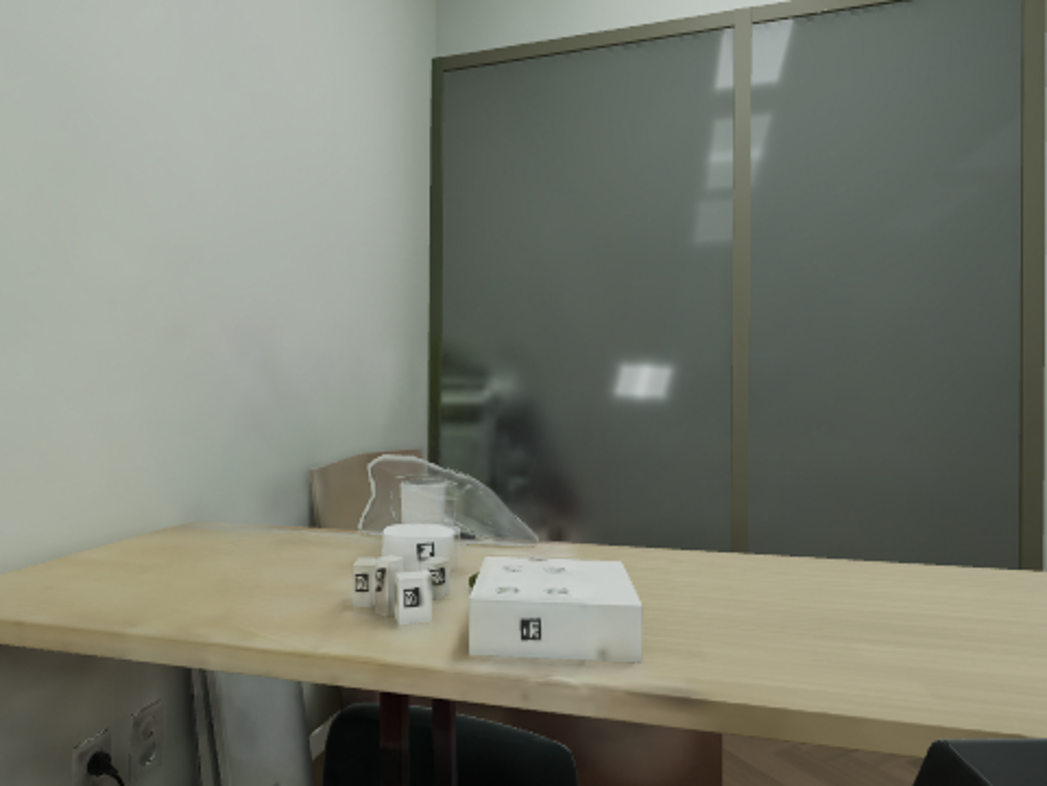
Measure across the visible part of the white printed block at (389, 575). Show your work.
True size ≈ 6.7 cm
Opposite edges: (389, 554), (389, 615)
Size in the image = 615 − 554 = 61 px
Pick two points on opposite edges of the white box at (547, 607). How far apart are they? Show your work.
True size ≈ 16.3 cm
Opposite edges: (469, 604), (642, 612)
Size in the image = √((642 − 469)² + (612 − 604)²) = 173 px
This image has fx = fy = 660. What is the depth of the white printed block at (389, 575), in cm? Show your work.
Depth = focal length × true size / size in the image = 660 × 6.7 / 61 = 72.5 cm
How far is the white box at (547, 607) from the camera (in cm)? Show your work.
Depth = focal length × true size / size in the image = 660 × 16.3 / 173 = 62.2 cm
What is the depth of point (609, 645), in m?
0.622
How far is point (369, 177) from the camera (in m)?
1.964
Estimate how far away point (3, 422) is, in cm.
94.0
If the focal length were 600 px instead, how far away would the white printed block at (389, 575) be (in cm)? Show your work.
Depth = focal length × true size / size in the image = 600 × 6.7 / 61 = 65.9 cm
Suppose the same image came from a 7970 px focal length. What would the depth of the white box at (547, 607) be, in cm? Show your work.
Depth = focal length × true size / size in the image = 7970 × 16.3 / 173 = 750.9 cm
